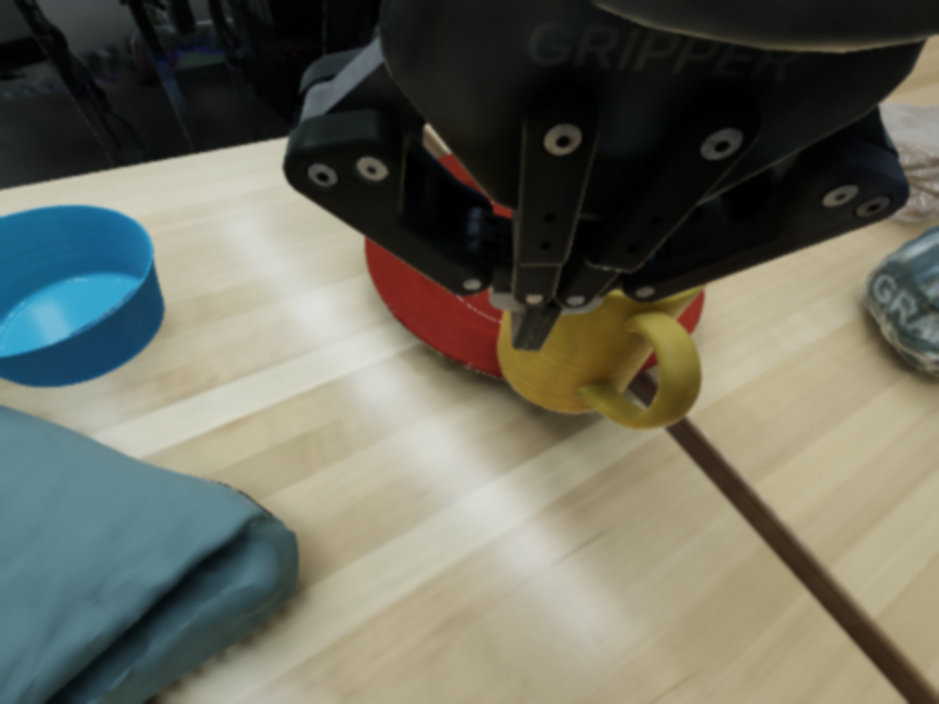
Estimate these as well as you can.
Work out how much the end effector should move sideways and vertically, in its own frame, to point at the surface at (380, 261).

Left: 79 mm, then up: 107 mm

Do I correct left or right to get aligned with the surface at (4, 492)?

Left

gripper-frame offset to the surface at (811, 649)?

Right: 155 mm, then down: 126 mm, then forward: 98 mm

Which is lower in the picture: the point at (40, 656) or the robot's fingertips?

The point at (40, 656)

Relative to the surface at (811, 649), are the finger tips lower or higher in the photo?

Higher

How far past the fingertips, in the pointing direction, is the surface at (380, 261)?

114 mm

